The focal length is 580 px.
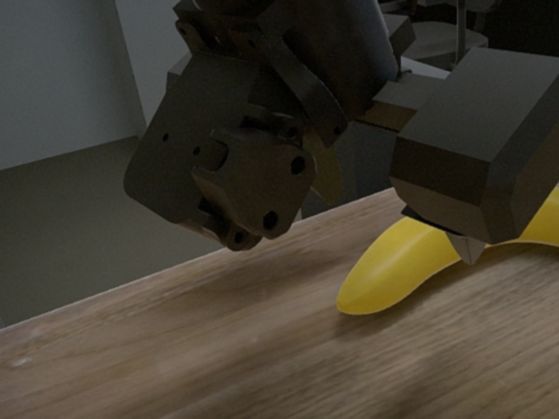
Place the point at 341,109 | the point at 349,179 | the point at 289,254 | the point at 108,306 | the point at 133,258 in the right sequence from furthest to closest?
1. the point at 133,258
2. the point at 349,179
3. the point at 289,254
4. the point at 108,306
5. the point at 341,109

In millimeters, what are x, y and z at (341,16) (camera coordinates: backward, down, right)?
(-184, -62, 20)

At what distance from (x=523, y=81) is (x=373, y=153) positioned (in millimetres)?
410

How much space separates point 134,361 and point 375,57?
185 mm

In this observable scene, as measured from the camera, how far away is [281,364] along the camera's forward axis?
0.27m

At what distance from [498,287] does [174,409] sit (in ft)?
0.56

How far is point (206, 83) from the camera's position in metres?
0.20

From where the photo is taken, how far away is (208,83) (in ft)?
0.64

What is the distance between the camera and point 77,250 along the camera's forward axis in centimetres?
207.5

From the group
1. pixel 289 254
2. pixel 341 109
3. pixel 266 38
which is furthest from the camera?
pixel 289 254

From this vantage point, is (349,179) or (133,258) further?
(133,258)

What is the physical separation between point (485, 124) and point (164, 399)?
7.24 inches

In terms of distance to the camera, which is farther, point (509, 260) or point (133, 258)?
point (133, 258)

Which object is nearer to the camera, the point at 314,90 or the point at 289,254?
the point at 314,90

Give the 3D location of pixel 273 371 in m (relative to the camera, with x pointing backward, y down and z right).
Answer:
(-0.267, 0.075, -0.003)

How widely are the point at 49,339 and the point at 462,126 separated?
0.24 m

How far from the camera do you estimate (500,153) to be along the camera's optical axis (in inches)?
6.12

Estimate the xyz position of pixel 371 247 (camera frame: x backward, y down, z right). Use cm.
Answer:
(-29.0, 1.9, 4.6)

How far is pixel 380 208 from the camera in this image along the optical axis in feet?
1.25

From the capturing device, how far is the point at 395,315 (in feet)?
0.95

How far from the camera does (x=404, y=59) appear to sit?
66.6cm

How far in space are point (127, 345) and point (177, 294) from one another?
43 millimetres

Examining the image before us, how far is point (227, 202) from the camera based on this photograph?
0.16 meters
